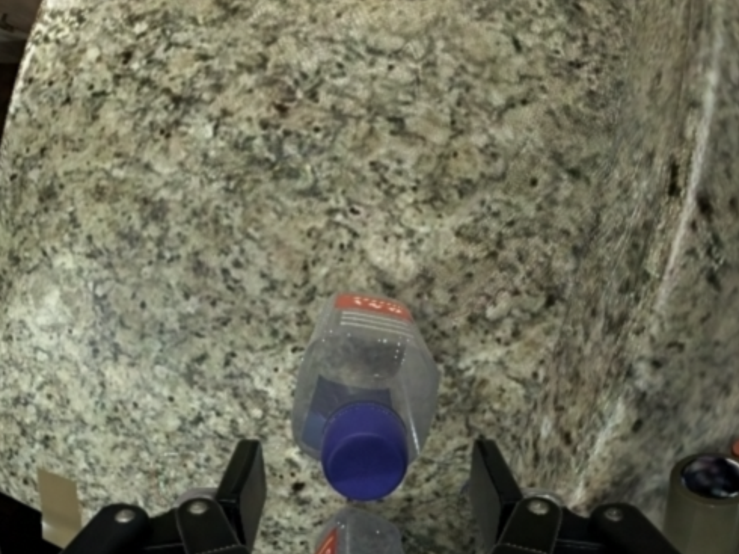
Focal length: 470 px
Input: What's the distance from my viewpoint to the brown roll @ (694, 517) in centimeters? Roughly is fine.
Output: 19
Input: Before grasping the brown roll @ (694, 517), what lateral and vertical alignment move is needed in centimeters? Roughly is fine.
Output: 17 to the right, 6 down
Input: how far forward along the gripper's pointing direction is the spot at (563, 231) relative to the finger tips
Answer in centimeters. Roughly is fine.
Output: 17
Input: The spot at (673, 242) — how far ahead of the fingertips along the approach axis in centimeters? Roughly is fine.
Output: 6
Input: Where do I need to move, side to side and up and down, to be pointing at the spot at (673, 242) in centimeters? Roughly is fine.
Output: 16 to the right, 8 up
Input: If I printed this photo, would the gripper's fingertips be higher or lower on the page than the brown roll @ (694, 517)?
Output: Higher
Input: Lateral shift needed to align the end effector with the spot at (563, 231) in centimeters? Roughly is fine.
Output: 14 to the right
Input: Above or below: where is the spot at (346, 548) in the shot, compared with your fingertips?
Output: Below
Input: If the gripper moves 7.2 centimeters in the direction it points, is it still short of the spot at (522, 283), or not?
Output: Yes
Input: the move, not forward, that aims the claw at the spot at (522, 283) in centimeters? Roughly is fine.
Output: 11 to the right, 4 up
